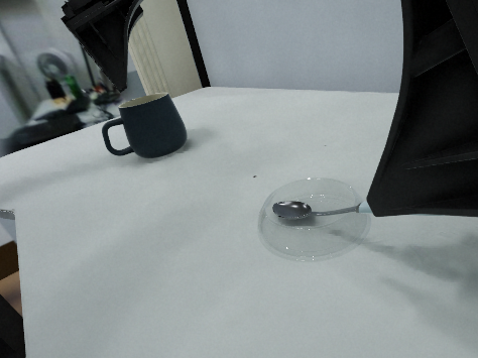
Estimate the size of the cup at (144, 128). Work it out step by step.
True size ≈ 12.2 cm
Opposite edges: (105, 142), (180, 117)
Apparent size = √((180 - 105)² + (142 - 117)²) = 79 px
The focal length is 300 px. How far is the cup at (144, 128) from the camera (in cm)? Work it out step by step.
Distance = focal length × true size / apparent size = 300 × 12.2 / 79 = 46.3 cm
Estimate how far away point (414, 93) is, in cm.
11.6
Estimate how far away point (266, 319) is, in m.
0.184
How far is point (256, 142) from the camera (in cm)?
45.4
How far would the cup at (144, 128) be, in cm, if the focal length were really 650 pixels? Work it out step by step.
Distance = focal length × true size / apparent size = 650 × 12.2 / 79 = 100.4 cm
